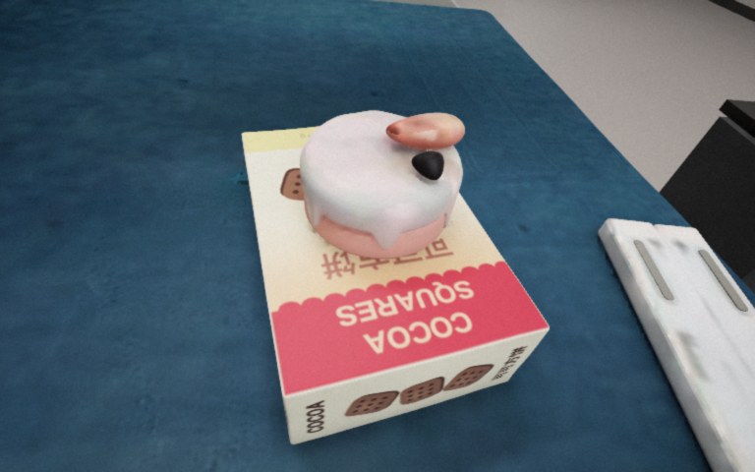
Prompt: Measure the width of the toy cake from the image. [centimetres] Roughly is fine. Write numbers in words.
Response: Six centimetres

